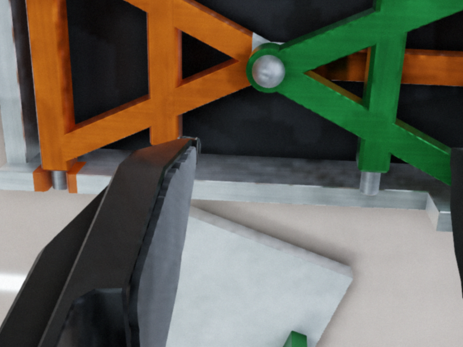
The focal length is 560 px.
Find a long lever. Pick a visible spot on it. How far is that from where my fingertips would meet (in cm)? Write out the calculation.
Where the fingertips would meet: pixel (327, 152), depth ≈ 11.7 cm
Long lever: pixel (47, 65), depth ≈ 14.6 cm
Ahead = object depth - fingertip depth = 14.6 - 11.7 = 2.9 cm
Right of the fingertips ≈ -7.0 cm
Down from the fingertips ≈ -2.2 cm
Straight-line distance = √(ahead² + right² + down²) = √(2.9² + (-7.0)² + (-2.2)²) = 7.9 cm
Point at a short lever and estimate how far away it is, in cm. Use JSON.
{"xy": [372, 32], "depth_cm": 13.1}
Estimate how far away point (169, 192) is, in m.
0.084
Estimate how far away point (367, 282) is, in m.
0.201
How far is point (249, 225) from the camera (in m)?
0.193
